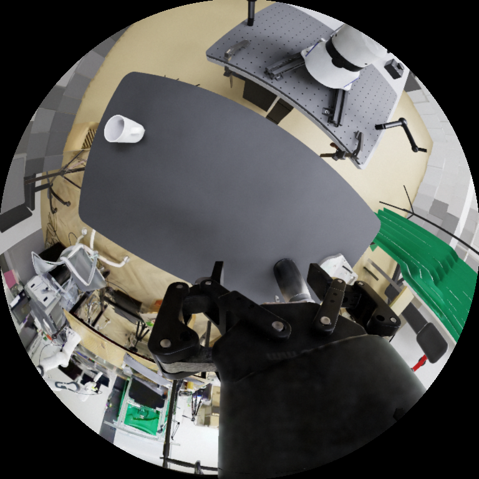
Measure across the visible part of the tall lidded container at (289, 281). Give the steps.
Physical size ≈ 8.9 cm
Opposite edges: (278, 286), (302, 276)
Size in the image = √((302 - 278)² + (286 - 276)²) = 26 px
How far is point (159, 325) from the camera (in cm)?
6.5
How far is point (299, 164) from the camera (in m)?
0.49
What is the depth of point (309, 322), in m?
0.07
